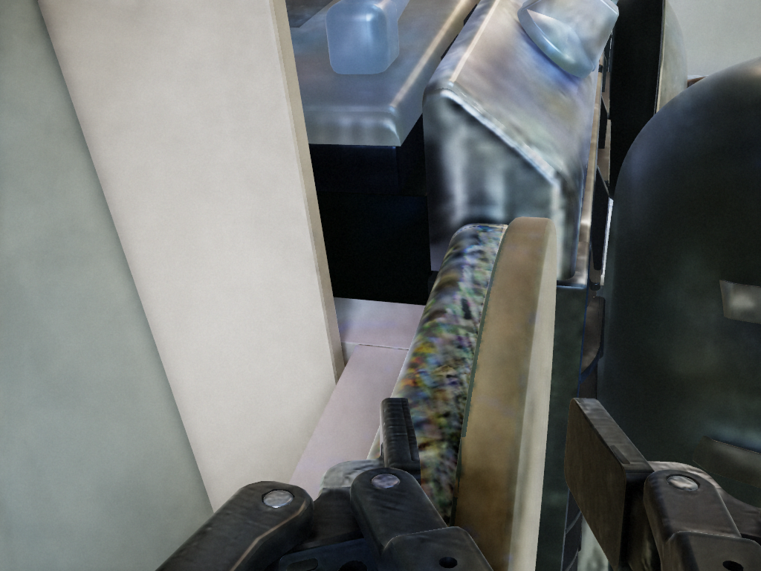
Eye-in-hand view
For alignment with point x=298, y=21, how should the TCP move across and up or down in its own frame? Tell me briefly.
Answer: Move 6.6 cm left and 12.6 cm up.
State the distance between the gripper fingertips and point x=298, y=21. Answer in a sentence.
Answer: The Euclidean distance from the gripper fingertips to point x=298, y=21 is 30.0 cm.
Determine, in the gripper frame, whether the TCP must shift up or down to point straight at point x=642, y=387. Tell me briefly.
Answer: It's down in the gripper's frame.
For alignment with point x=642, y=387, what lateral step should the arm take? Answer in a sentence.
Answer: The lateral shift required before the jaws line up with point x=642, y=387 is 9.5 cm right.
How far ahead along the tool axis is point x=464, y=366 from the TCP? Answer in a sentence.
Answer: Moving straight along its axis, the tool tip reaches the level of point x=464, y=366 after 4.7 cm.
